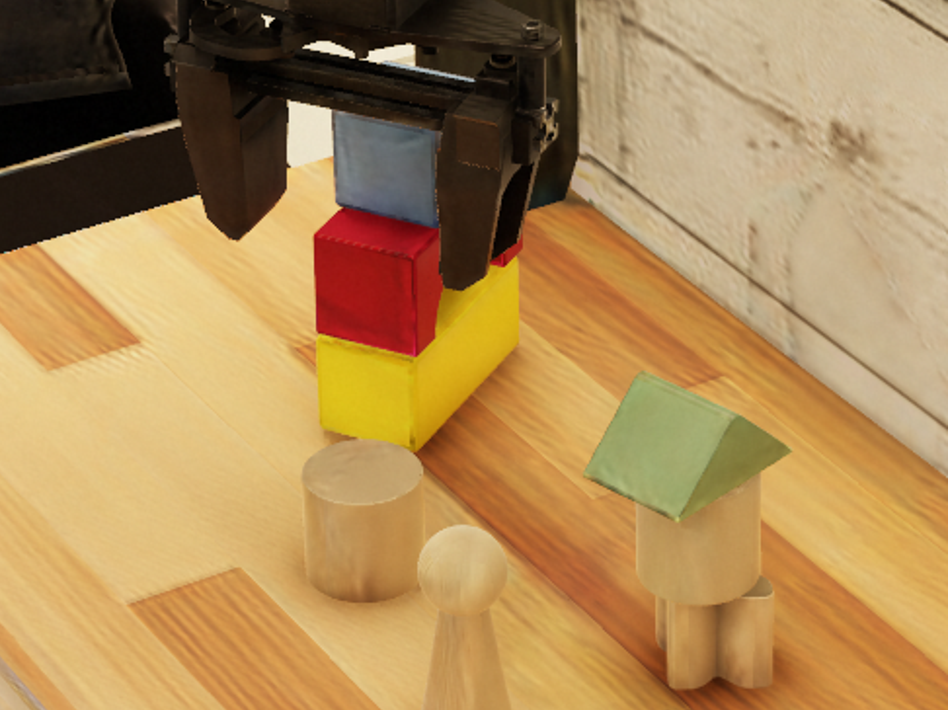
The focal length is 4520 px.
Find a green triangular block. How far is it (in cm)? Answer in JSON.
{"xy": [642, 463], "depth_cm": 102.1}
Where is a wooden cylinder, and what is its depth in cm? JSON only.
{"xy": [369, 543], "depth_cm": 107.8}
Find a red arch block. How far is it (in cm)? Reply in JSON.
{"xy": [369, 272], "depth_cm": 112.7}
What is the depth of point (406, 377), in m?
1.134
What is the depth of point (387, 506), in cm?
107.4
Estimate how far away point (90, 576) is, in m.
1.102
